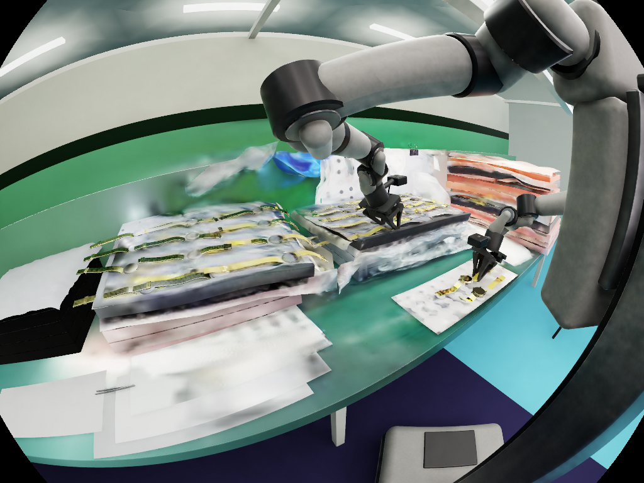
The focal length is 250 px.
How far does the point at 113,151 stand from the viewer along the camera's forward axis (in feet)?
1.974

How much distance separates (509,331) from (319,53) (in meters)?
1.903

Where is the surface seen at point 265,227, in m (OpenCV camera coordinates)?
(-0.153, -0.036, 0.666)

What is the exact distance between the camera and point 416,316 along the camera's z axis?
0.520 metres

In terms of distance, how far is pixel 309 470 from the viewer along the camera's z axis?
0.705 m

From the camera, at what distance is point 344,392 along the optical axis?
1.177 ft

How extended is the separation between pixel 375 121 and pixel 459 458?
138.7 cm

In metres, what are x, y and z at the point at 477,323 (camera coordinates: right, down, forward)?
(1.047, 0.552, 1.411)

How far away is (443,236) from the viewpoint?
30.52 inches

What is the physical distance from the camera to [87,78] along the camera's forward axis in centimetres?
45.4

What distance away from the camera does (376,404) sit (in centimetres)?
99.1

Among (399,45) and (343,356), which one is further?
(343,356)

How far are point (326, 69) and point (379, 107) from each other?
3.131 feet

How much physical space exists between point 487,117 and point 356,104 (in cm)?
188.3

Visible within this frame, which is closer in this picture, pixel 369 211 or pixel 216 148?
pixel 369 211

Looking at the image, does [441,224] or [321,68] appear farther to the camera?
[441,224]

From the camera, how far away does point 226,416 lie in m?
0.310
